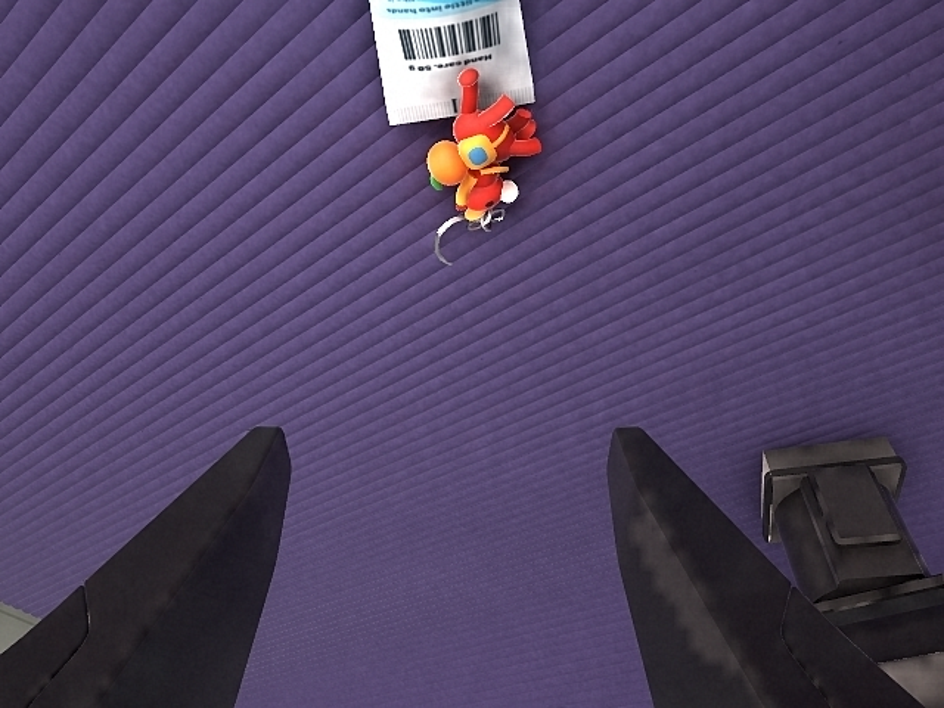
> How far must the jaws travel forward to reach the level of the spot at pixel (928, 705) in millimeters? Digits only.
31
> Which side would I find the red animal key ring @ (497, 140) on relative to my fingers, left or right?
right
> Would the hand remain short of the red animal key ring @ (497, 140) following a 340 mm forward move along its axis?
No.
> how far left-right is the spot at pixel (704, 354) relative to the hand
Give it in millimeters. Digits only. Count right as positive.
+111
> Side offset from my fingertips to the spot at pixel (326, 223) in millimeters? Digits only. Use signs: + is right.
-55
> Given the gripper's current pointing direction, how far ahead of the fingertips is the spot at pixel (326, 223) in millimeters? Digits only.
165
